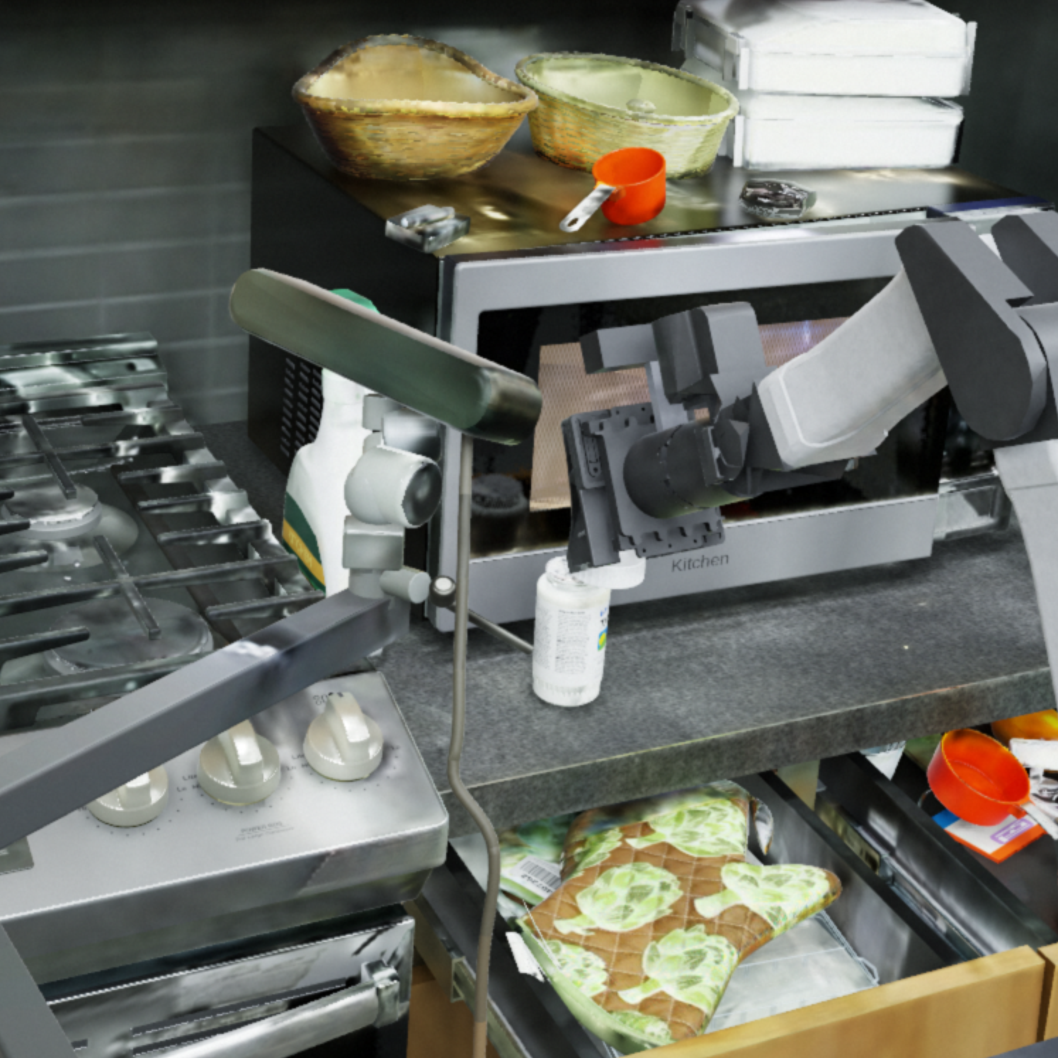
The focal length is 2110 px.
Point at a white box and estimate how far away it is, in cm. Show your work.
Pixel: (768, 19)
Endpoints: (672, 32), (974, 40)
Apparent size = √((974 − 672)² + (40 − 32)²) = 302 px
Actual size ≈ 28.0 cm
Distance = focal length × actual size / apparent size = 2110 × 28.0 / 302 = 195.6 cm
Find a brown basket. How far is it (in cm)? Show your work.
Pixel: (429, 98)
Endpoints: (301, 107), (536, 107)
Apparent size = 536 − 301 = 235 px
Actual size ≈ 18.4 cm
Distance = focal length × actual size / apparent size = 2110 × 18.4 / 235 = 165.2 cm
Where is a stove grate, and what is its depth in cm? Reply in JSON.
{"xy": [278, 570], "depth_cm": 150.4}
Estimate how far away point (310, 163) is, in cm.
172.5
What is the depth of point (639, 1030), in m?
1.32
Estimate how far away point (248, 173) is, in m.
1.91
